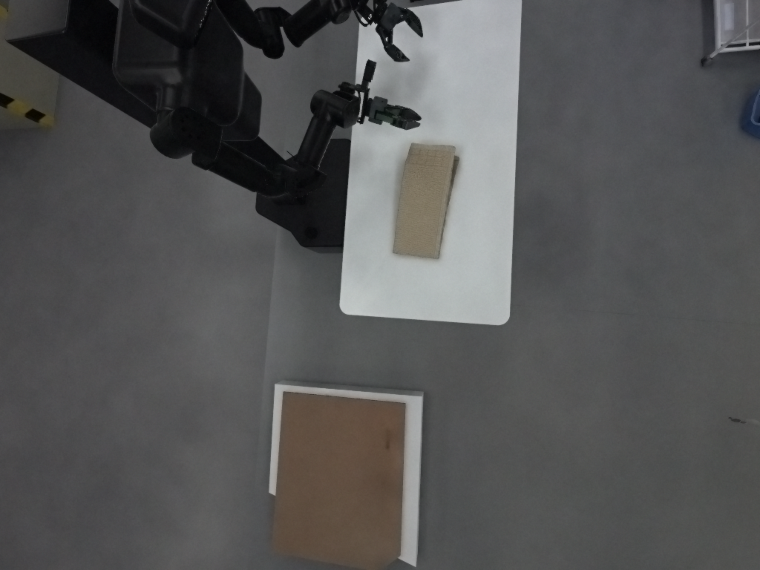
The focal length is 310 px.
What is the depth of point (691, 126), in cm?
168.4
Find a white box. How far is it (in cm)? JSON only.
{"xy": [416, 401], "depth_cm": 175.8}
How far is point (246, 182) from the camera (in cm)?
87.8
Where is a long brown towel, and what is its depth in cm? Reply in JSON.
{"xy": [421, 165], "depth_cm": 110.2}
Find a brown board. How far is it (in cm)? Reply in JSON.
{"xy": [349, 512], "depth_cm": 177.1}
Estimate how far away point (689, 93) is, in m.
1.70
